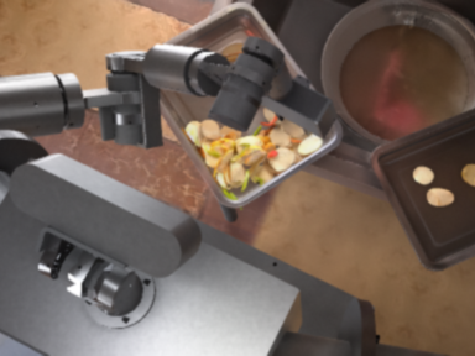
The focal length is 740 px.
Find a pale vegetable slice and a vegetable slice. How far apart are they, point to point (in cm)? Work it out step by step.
Pale vegetable slice: pixel (238, 148), depth ≈ 134.6 cm
Vegetable slice: pixel (443, 197), depth ≈ 133.9 cm
Gap in the image plane ≈ 38.2 cm
Depth gap = 134.6 − 133.9 = 0.7 cm
Distance = √(gap in the image plane² + depth gap²) = √(38.2² + 0.7²) = 38.2 cm
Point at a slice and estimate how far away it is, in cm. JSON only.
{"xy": [473, 177], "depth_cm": 135.1}
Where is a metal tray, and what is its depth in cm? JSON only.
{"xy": [473, 132], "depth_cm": 139.2}
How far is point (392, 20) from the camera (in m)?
1.68
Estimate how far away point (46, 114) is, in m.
1.12
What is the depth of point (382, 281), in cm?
216.9
